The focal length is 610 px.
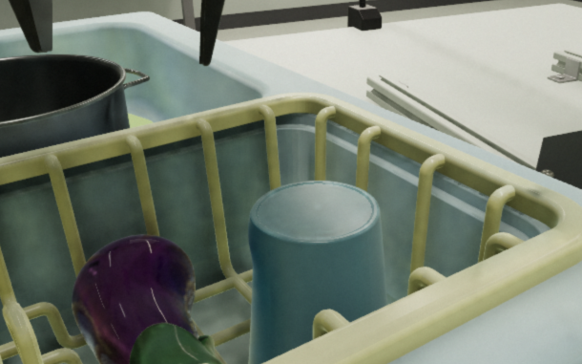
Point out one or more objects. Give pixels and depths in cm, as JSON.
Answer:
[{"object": "purple eggplant", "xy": [136, 318], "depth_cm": 16.2}]

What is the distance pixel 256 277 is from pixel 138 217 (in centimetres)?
7.3

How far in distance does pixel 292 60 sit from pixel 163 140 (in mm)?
508

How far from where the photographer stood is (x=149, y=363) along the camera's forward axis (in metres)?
0.149

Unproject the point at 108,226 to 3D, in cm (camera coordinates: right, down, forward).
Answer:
(-6.3, 1.5, 21.0)

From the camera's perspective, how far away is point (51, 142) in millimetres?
215

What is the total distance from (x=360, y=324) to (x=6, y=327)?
14.2 cm

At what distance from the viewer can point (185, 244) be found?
0.751 feet

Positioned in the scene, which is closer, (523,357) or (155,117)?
(523,357)

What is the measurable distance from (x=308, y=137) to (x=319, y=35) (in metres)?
0.599

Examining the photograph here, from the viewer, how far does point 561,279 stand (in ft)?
0.434

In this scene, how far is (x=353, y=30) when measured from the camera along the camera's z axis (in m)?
0.828

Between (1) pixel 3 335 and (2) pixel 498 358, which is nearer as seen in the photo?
(2) pixel 498 358

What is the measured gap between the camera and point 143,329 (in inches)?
6.27

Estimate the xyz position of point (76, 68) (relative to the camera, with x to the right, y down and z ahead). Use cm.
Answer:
(-9.9, -5.3, 28.3)

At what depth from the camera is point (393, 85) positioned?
550 mm

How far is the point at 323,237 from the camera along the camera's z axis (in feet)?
0.472

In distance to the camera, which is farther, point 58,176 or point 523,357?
point 58,176
